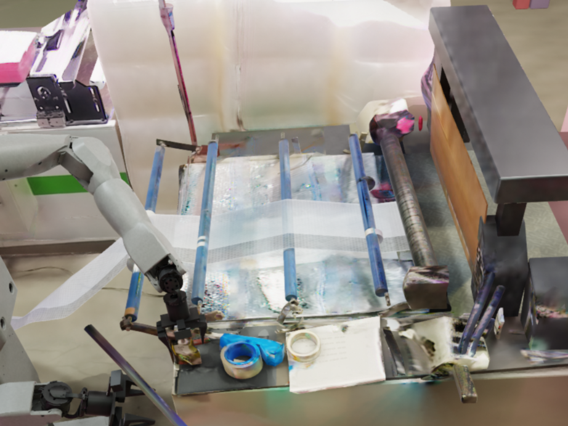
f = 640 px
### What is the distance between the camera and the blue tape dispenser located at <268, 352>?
roughly 1.77m

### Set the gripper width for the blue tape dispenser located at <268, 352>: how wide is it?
roughly 0.12m

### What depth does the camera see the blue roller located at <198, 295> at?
roughly 1.86m

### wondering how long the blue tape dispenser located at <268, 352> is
roughly 0.17m

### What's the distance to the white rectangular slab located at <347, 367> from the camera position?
roughly 1.78m

